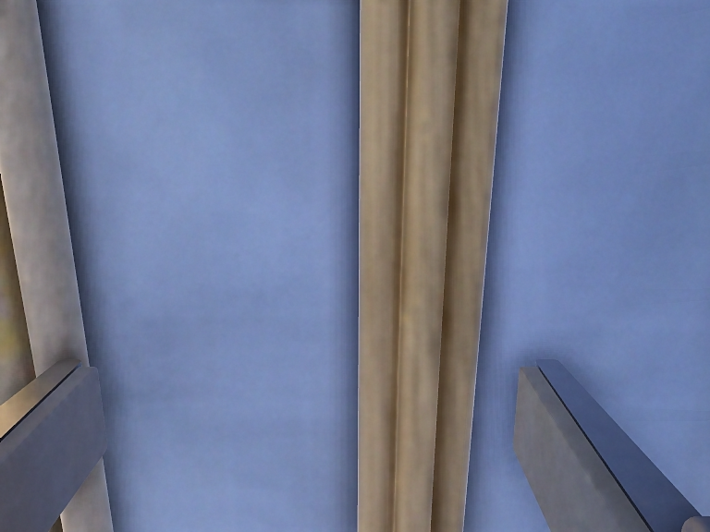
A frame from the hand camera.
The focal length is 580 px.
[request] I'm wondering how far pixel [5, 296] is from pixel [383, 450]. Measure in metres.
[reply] 0.076
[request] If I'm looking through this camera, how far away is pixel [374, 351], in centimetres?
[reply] 10.9
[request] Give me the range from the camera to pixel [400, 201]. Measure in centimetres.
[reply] 10.2
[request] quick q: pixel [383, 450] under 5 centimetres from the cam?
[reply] No.
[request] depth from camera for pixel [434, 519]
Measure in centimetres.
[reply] 12.1
